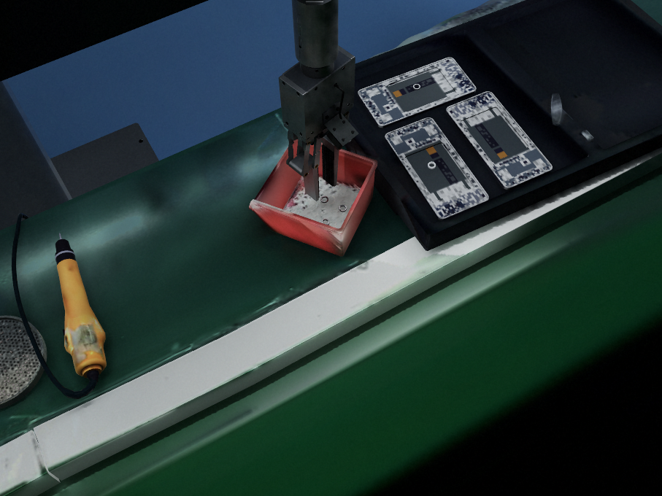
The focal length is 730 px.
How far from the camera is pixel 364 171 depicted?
1007 millimetres

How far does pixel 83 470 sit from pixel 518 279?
2.029ft

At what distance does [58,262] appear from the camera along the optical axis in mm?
971

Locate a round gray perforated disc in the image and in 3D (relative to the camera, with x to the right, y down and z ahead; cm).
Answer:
[10, 393], at (-39.3, 17.9, 89.3)

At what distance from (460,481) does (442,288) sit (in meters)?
0.260

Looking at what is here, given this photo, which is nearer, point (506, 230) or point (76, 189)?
point (506, 230)

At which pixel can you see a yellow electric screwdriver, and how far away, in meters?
(79,345), 0.892 meters

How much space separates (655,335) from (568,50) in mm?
464

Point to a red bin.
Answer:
(268, 211)

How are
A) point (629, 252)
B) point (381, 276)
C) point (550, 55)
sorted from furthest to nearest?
point (550, 55) → point (629, 252) → point (381, 276)

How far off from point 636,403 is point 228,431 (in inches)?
20.10

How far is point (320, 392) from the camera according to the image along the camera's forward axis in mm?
937

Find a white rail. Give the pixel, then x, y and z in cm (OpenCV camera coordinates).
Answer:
(212, 384), at (-14.6, 16.7, 89.8)

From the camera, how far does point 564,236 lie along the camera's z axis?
1051mm

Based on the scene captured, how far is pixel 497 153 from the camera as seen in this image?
104.5cm

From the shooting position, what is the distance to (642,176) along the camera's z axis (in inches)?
43.44

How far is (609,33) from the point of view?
3.834 ft

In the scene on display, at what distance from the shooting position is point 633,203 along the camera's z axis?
107.8 centimetres

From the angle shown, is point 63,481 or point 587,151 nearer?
point 63,481

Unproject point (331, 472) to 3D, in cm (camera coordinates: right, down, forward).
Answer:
(0.0, 27.1, 88.6)

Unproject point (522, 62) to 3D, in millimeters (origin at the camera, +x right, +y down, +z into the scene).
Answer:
(297, -288, 1139)

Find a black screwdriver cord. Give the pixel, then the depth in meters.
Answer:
(66, 393), 0.864 meters
